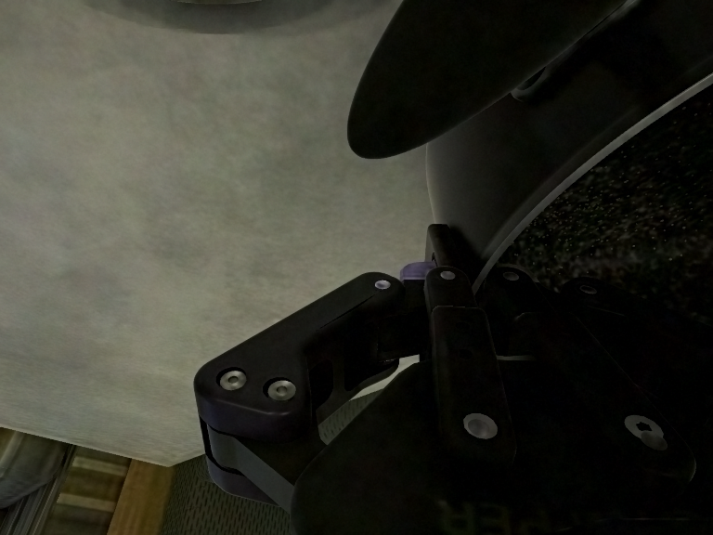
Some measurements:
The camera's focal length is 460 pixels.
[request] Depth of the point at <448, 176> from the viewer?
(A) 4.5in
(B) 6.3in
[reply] (B) 6.3in
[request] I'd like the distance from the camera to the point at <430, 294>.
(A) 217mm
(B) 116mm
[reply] (B) 116mm
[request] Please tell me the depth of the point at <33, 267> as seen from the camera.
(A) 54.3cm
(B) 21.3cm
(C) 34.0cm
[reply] (C) 34.0cm
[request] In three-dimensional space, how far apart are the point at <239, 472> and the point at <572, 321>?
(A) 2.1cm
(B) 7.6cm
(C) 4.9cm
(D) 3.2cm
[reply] (B) 7.6cm
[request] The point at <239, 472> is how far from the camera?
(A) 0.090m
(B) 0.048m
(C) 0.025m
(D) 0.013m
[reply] (A) 0.090m
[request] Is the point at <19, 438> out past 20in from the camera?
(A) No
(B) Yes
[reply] (B) Yes
